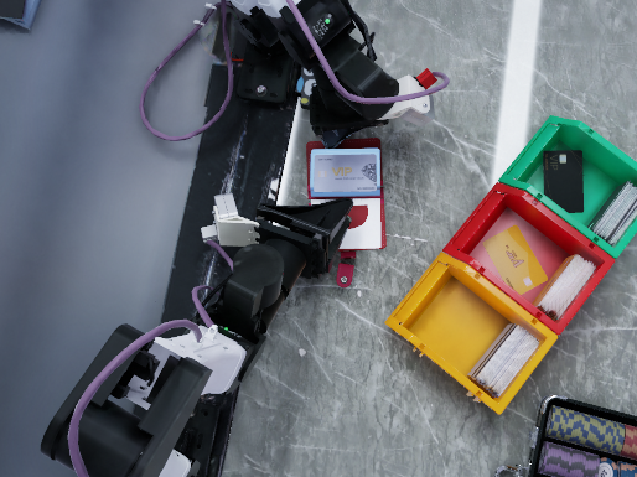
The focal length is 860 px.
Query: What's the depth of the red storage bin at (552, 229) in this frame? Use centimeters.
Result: 110.3 centimeters
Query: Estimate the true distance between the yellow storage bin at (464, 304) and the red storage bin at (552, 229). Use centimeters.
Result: 15.3 centimeters
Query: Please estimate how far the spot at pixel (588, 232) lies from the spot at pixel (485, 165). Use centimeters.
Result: 18.0 centimeters
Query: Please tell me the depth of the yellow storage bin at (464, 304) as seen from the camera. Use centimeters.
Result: 114.0 centimeters
